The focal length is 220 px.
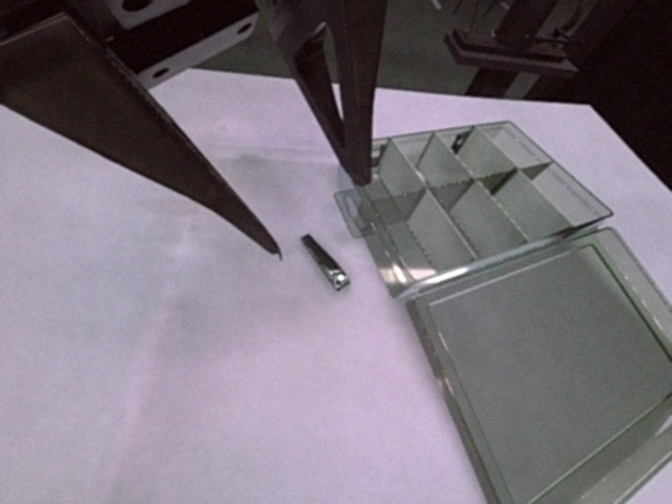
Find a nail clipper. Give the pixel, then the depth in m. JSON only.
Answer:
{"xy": [336, 271], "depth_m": 0.159}

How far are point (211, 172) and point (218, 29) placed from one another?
0.057 metres

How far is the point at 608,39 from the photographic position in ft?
2.994

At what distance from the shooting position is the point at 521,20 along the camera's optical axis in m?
0.355

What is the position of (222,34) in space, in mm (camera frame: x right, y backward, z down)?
(-41, -80, -79)

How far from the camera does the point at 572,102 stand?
1.022 meters

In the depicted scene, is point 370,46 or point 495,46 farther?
point 495,46

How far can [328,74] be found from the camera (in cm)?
10.0

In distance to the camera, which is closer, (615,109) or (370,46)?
(370,46)

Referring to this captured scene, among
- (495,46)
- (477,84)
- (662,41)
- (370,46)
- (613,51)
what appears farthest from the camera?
(613,51)

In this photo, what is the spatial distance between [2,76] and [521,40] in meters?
0.595

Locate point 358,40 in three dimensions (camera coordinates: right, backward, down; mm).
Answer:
(7, -65, -62)

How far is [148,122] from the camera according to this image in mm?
50

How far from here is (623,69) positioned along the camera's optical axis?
0.870 meters

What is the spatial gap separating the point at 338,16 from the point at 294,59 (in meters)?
0.041

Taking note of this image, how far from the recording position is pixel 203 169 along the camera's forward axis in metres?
0.061

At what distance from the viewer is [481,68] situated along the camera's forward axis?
43.9cm

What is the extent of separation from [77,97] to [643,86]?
1504 millimetres
